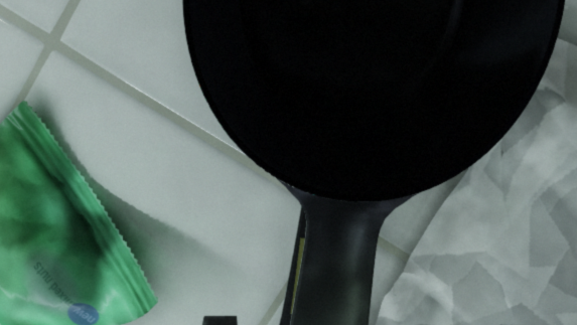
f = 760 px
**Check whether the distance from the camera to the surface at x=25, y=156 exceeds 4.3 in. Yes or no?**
yes

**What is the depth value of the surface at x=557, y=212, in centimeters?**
23.5 cm

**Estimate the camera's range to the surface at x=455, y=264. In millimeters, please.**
245 mm

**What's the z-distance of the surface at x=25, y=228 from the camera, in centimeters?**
24.1 cm

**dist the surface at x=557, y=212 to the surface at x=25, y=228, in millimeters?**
164 mm

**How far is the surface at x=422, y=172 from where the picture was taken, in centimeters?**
19.5 cm

